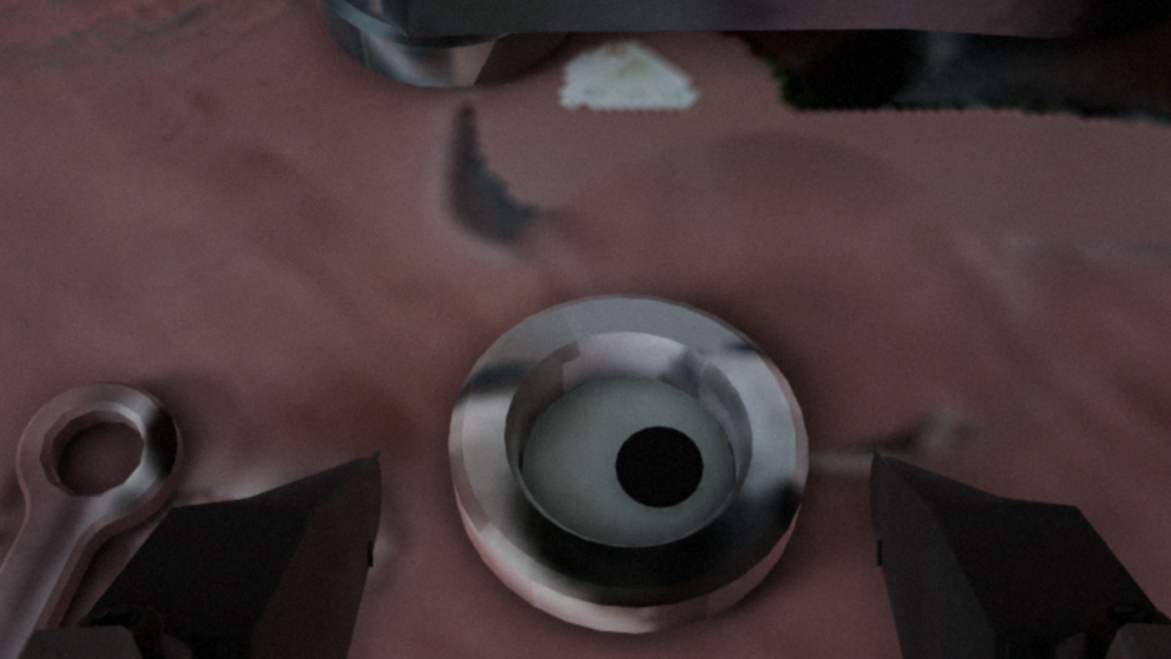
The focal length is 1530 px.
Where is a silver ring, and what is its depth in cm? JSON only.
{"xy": [652, 445], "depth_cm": 17.5}
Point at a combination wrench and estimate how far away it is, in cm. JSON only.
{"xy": [20, 607], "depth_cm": 16.4}
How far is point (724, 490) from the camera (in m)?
0.173
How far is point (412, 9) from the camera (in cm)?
18.6
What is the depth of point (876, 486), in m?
0.158
